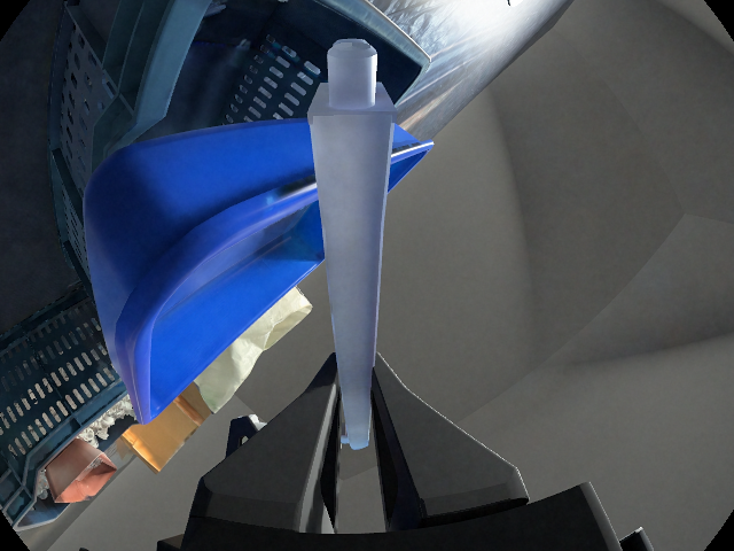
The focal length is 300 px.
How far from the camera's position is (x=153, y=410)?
25.1 centimetres

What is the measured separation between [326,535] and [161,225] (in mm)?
103

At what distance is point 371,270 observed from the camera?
62 mm

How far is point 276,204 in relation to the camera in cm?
10.8

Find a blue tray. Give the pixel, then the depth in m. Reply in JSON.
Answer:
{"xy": [192, 215], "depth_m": 0.096}

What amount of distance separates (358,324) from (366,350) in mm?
14

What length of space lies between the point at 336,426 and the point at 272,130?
173 millimetres

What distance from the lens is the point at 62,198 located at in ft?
0.766

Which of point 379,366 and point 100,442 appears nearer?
point 379,366

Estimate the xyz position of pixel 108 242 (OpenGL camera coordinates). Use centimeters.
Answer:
(-10.0, 1.3, -8.6)

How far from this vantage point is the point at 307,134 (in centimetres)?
19.6

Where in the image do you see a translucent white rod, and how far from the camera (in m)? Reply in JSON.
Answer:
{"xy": [360, 121], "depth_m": 0.035}

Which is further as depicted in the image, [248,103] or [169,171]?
[248,103]

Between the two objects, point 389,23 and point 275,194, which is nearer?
point 275,194

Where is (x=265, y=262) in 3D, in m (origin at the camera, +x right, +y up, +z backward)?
(-0.170, 0.022, -0.483)

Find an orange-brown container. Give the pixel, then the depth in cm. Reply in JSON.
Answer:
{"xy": [77, 454], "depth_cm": 24.1}

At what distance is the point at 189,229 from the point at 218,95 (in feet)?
1.468

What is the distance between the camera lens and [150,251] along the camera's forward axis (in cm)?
8.4

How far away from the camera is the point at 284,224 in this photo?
0.487 metres

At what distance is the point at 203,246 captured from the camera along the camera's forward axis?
0.081 metres
